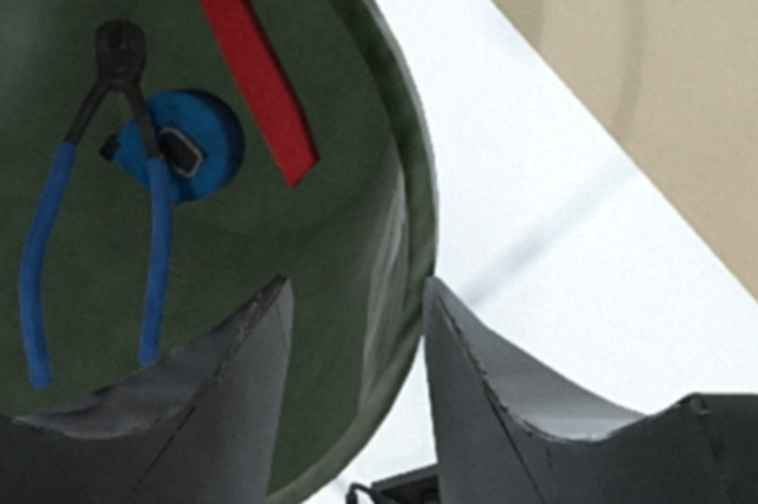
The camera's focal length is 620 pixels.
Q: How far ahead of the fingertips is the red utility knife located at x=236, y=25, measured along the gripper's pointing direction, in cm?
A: 20.9
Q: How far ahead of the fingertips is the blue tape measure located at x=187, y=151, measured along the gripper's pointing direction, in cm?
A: 16.5
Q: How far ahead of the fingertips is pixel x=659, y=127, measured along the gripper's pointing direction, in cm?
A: 16.0
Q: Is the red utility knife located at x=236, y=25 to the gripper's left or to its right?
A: left
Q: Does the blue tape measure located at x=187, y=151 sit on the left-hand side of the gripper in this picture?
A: Yes
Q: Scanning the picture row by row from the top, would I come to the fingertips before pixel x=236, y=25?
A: No
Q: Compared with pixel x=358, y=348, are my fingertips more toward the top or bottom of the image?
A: Top
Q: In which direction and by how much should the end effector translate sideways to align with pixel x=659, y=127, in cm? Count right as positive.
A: 14.9
